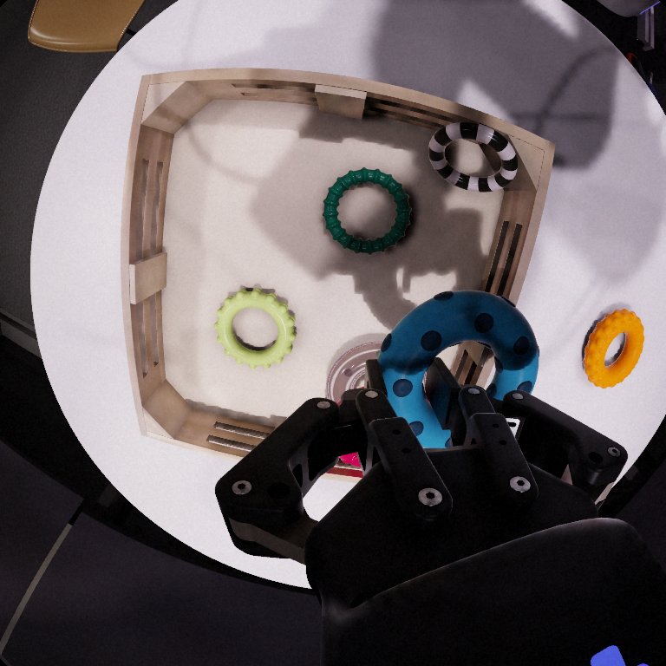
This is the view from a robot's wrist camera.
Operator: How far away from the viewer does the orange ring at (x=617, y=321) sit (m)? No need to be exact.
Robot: The camera is separated from the orange ring at (x=617, y=321) by 0.22 m.
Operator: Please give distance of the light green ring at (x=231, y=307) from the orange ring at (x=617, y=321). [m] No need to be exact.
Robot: Taking depth into account, the light green ring at (x=231, y=307) and the orange ring at (x=617, y=321) are 0.35 m apart.
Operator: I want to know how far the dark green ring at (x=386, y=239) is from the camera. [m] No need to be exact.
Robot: In this image, the depth of the dark green ring at (x=386, y=239) is roughly 0.22 m.
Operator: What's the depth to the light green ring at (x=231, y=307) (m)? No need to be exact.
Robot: The camera's distance to the light green ring at (x=231, y=307) comes out to 0.24 m.
